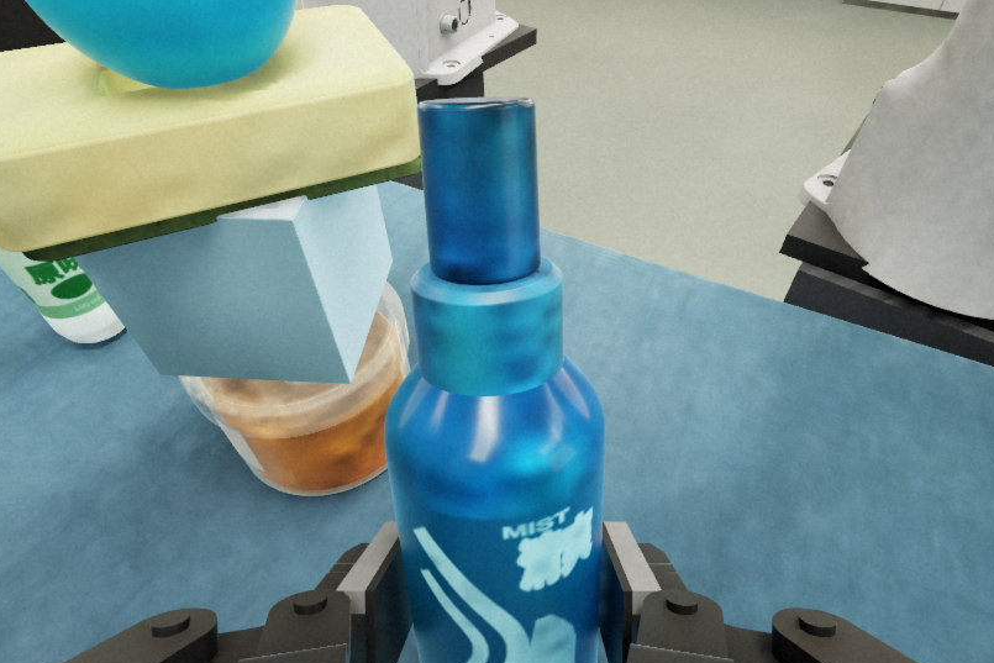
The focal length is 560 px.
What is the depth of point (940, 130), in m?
0.29
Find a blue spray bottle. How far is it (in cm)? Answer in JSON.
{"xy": [506, 493], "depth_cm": 8.8}
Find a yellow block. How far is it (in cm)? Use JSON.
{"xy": [33, 188], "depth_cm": 12.6}
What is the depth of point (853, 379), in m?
0.29
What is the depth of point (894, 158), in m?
0.31
